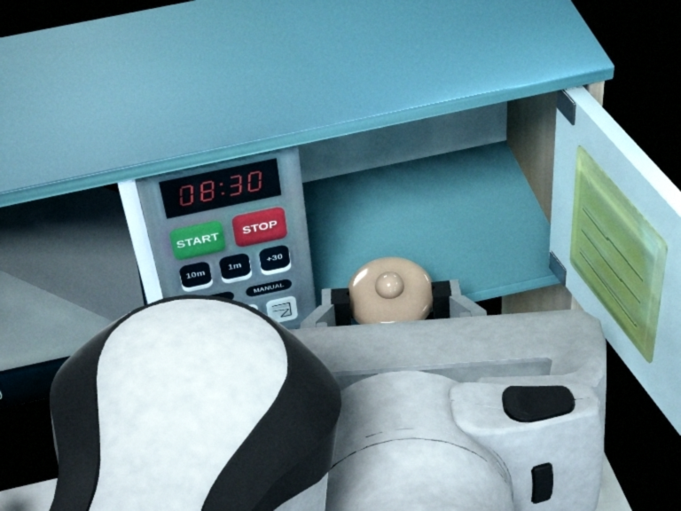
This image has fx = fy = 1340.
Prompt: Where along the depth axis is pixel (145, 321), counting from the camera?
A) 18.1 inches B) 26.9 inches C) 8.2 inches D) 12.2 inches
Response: A)

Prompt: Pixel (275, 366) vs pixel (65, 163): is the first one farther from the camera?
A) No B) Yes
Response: A)

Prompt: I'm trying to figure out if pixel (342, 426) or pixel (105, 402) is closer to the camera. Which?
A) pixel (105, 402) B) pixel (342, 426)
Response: A)

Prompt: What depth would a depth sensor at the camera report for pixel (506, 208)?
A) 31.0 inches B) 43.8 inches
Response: A)

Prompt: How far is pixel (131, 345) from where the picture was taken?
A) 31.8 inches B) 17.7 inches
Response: B)

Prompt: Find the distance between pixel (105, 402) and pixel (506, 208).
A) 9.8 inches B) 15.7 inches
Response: B)

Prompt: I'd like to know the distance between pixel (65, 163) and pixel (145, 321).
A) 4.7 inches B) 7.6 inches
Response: B)

